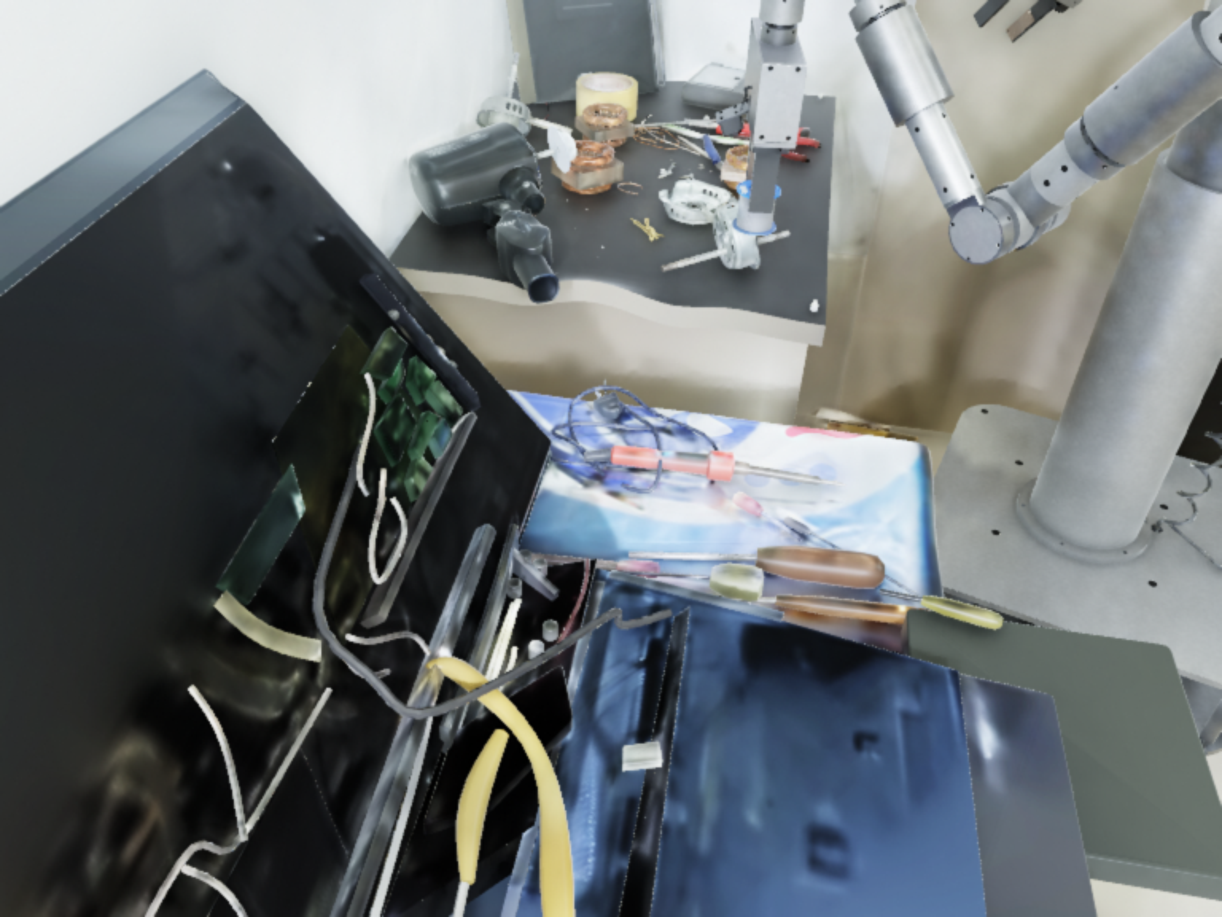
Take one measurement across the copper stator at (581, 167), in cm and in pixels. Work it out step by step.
Physical size ≈ 9.9 cm
Opposite edges: (552, 167), (623, 167)
Apparent size = 623 - 552 = 71 px
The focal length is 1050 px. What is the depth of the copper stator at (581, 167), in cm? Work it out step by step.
Distance = focal length * physical size / apparent size = 1050 * 9.9 / 71 = 146.4 cm
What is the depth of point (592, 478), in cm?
102.9
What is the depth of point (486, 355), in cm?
138.9
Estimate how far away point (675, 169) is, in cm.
153.6
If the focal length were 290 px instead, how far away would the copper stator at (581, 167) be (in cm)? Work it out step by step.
Distance = focal length * physical size / apparent size = 290 * 9.9 / 71 = 40.4 cm
